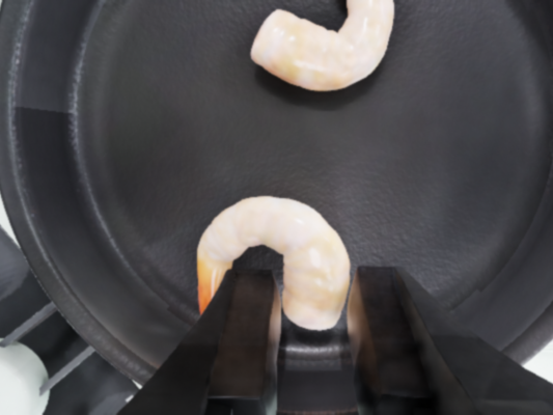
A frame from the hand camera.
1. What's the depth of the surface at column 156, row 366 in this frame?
~124mm
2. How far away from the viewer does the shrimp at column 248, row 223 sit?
~111mm
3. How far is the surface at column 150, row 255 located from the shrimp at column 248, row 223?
~51mm
